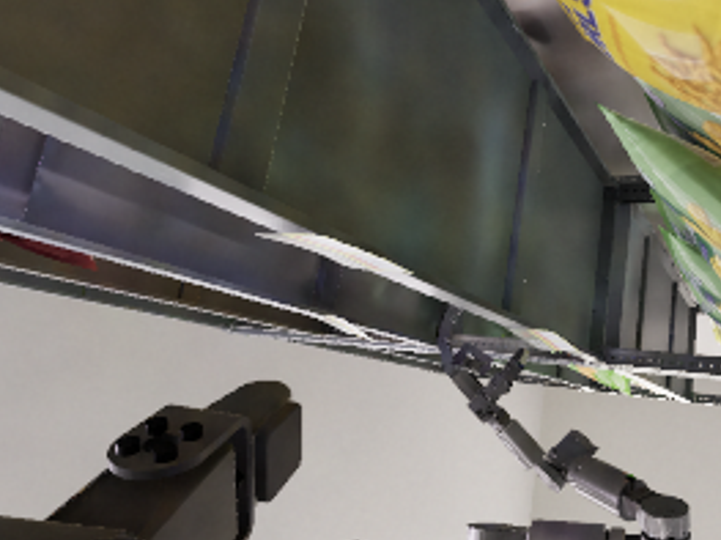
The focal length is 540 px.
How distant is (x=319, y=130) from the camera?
482mm

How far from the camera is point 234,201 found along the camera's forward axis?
0.393 meters

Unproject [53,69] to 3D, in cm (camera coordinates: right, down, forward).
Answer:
(-14.8, -10.3, 34.7)

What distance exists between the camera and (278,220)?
1.369 ft

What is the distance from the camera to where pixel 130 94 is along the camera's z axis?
14.74 inches

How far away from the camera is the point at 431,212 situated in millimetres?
601

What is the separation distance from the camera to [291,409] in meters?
0.136

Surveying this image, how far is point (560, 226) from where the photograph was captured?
888mm

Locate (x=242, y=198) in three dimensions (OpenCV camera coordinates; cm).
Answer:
(-6.3, -4.4, 38.6)

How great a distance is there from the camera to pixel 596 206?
103.6 cm

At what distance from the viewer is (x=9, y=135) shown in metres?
0.675

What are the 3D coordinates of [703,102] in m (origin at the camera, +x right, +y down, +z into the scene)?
(0.184, -0.088, 0.251)
